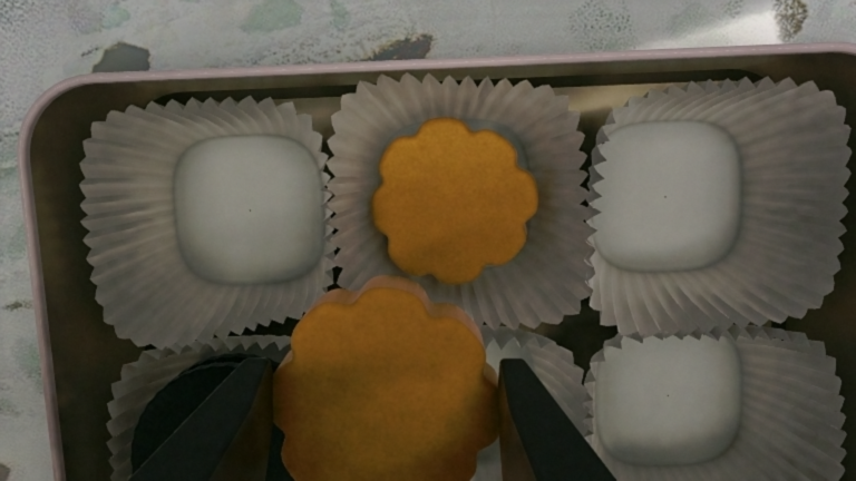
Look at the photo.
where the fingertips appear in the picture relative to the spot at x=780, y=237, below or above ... Below.
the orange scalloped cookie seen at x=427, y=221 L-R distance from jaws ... 0.009 metres right.
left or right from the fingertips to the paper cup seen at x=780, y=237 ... Right.
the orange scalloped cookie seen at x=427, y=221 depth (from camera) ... 0.184 metres.
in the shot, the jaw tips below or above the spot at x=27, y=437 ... Above.
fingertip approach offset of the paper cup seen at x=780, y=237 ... 0.058 metres.
